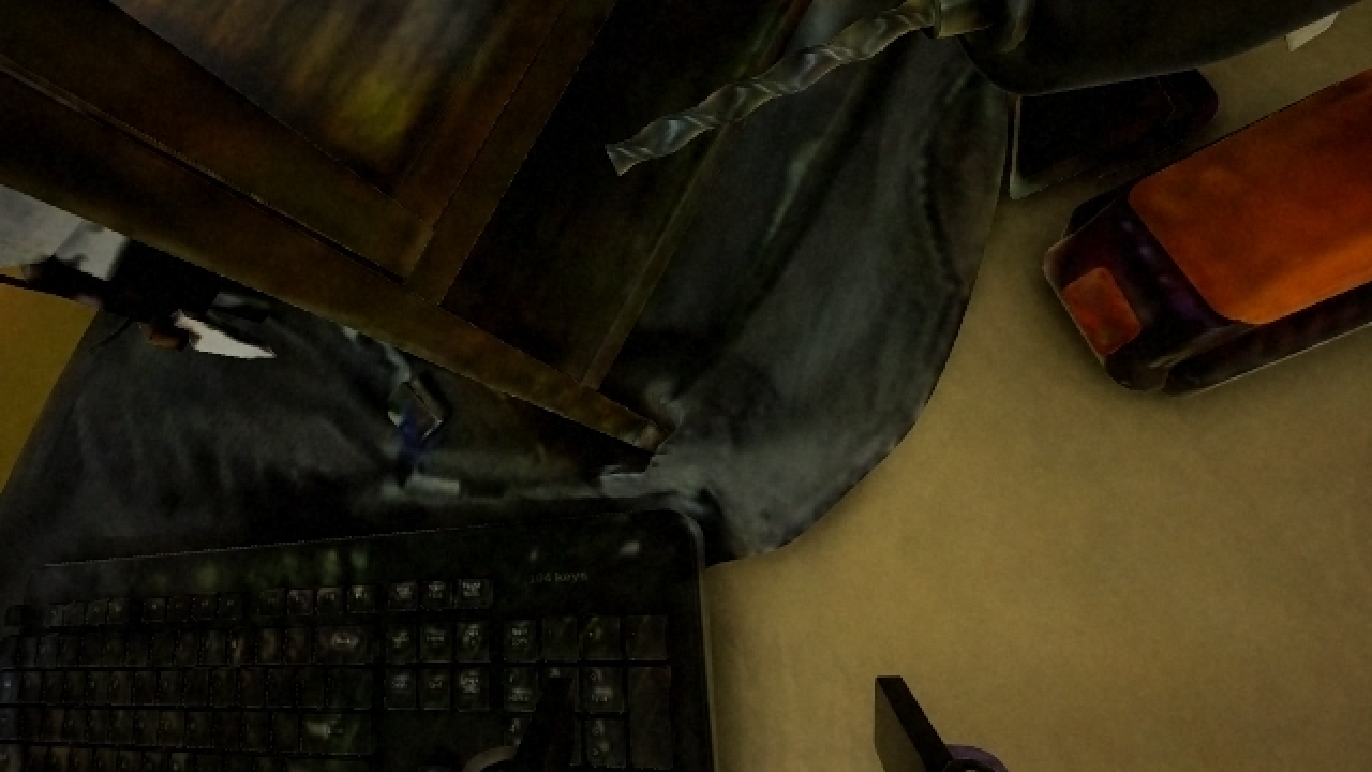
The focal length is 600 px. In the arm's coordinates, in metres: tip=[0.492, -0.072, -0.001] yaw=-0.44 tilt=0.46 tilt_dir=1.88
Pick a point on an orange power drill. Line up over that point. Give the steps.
Orange power drill: at (1289, 228)
Where the gripper would land: (766, 651)
Error right in the picture: about 0.174 m
Error up in the picture: about 0.133 m
Picture right, in the arm's axes = (cos(yaw), sin(yaw)) = (cos(-0.44), sin(-0.44)) = (0.905, -0.426)
Picture up, in the arm's axes = (-sin(yaw), cos(yaw)) = (0.426, 0.905)
Move = error right * picture right + error up * picture up = 0.174 * (0.905, -0.426) + 0.133 * (0.426, 0.905) = (0.214, 0.046) m
New position = tip + move = (0.492, -0.072) + (0.214, 0.046) = (0.706, -0.026) m
Distance to move = sqrt(0.214^2 + 0.046^2) = 0.219 m
Lined up before moving (within 0.02 m)? 0.219 >= 0.02, so no
